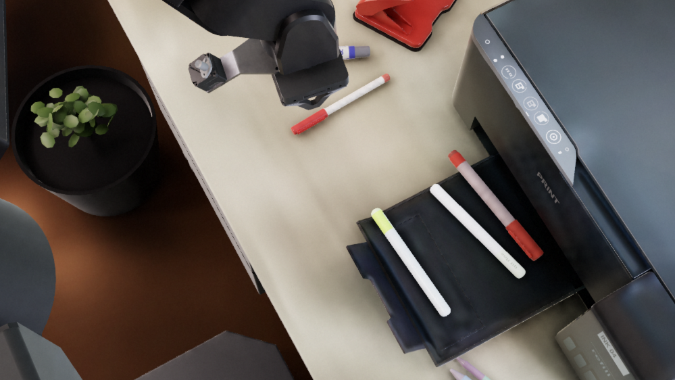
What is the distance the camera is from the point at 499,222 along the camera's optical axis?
0.87 m

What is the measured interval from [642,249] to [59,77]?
3.972 feet

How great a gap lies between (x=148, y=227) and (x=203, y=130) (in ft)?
2.57

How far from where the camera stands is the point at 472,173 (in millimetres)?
871

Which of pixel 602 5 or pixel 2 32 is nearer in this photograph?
pixel 2 32

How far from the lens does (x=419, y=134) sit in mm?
934

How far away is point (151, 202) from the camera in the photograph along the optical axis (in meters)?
1.69

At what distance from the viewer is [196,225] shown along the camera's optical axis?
1.67 m

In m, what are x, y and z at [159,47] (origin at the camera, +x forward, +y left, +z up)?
(0.971, 0.213, 0.170)

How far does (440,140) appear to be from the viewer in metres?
0.93

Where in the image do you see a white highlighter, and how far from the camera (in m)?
(411, 264), 0.835 m

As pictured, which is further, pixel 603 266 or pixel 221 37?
pixel 221 37

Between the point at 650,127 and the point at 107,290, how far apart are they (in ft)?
3.86

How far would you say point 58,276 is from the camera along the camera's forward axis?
64.06 inches

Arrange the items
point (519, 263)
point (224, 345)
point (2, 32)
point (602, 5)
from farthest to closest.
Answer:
point (224, 345), point (519, 263), point (602, 5), point (2, 32)

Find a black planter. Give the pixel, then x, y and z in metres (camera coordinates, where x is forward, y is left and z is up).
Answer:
(72, 149), at (1.542, 0.502, 0.076)

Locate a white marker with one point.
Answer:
[497,248]

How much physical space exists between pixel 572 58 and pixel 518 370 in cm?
32.0

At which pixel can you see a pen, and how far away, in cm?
[482, 376], 82.8 cm

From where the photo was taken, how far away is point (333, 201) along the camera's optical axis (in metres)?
0.90

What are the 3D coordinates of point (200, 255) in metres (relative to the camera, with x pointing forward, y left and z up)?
(1.646, 0.278, -0.133)

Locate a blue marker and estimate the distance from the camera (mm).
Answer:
(354, 53), 955 mm
